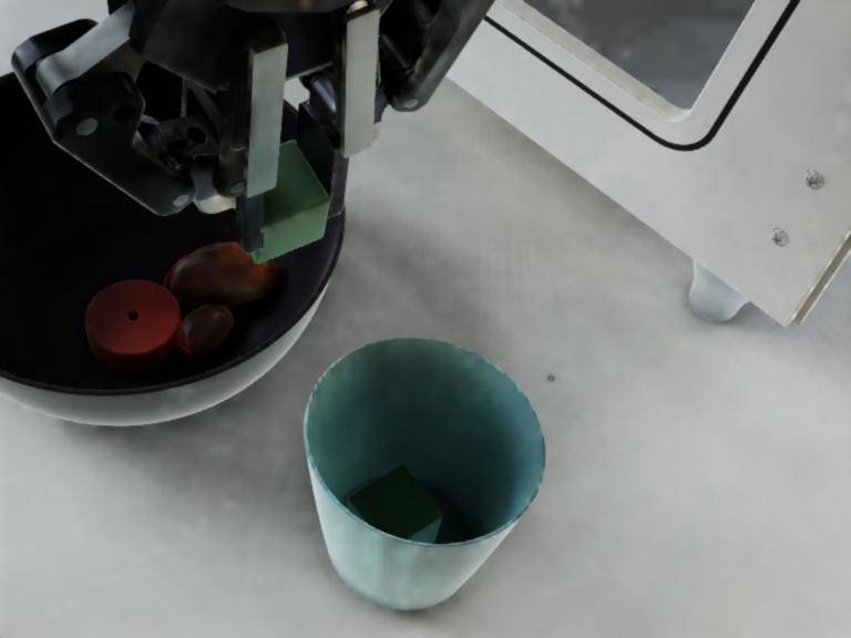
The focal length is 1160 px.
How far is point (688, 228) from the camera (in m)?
0.451
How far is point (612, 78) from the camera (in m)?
0.436
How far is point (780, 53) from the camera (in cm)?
37.5
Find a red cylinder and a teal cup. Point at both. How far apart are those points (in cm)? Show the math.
Red cylinder: at (132, 317), depth ≈ 47.5 cm
Teal cup: at (377, 414), depth ≈ 42.9 cm
Difference in the image plane ≈ 10.8 cm
Depth difference = 47.5 - 42.9 = 4.6 cm
Total distance = √(difference in the image plane² + depth difference²) = √(10.8² + 4.6²) = 11.7 cm
